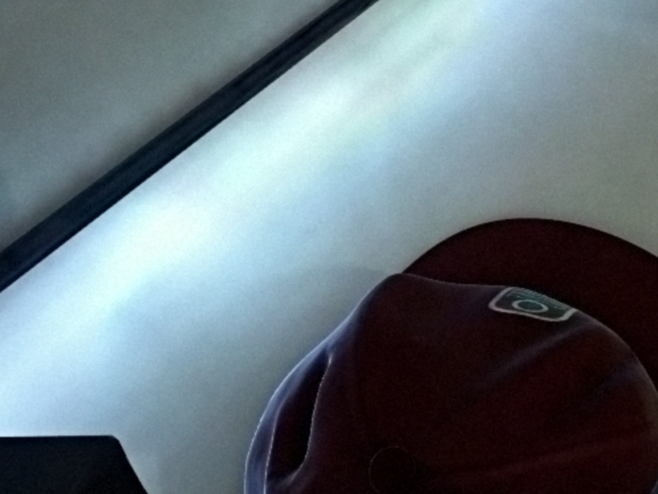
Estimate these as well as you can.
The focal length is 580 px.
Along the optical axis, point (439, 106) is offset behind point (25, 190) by 104 mm.
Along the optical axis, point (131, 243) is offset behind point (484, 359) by 173 mm.
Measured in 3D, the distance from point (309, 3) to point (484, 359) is 282 mm.
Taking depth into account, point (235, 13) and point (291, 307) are 172 mm apart.
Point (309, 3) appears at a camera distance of 395 mm.
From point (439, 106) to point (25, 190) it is 265 mm.
